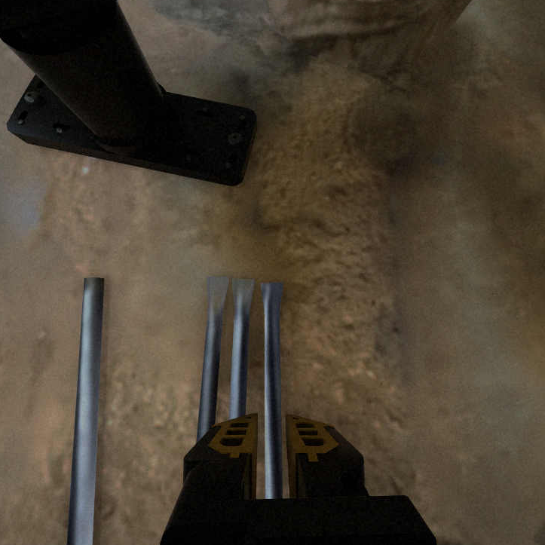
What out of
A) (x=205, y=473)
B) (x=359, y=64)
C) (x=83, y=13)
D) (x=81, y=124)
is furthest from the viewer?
(x=359, y=64)

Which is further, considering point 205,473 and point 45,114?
point 45,114

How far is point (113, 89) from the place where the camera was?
10.7cm

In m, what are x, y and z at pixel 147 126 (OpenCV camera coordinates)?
(-0.094, -0.110, 0.133)

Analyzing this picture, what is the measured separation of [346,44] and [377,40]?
0.03 meters

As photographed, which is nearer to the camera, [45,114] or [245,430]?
[245,430]

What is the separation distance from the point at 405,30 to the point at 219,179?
212 mm

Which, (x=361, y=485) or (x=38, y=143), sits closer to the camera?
(x=361, y=485)

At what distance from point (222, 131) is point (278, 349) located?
18.0cm

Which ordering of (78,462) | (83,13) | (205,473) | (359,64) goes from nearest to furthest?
1. (205,473)
2. (83,13)
3. (78,462)
4. (359,64)

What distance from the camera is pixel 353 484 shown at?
0.07 meters

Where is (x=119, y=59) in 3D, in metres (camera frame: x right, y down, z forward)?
(-0.088, -0.122, 0.101)

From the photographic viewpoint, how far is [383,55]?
0.585ft

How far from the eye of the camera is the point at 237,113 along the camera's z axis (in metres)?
0.15

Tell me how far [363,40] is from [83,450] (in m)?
0.39

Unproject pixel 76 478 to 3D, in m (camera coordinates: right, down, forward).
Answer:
(-0.121, 0.126, 0.109)

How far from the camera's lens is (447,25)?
0.571 ft

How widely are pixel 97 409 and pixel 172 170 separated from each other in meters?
0.18

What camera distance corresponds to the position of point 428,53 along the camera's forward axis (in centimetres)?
19.6

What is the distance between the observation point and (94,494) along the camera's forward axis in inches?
4.56

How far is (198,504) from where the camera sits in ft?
0.17

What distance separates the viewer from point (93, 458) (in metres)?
0.12

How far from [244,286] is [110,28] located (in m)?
0.16
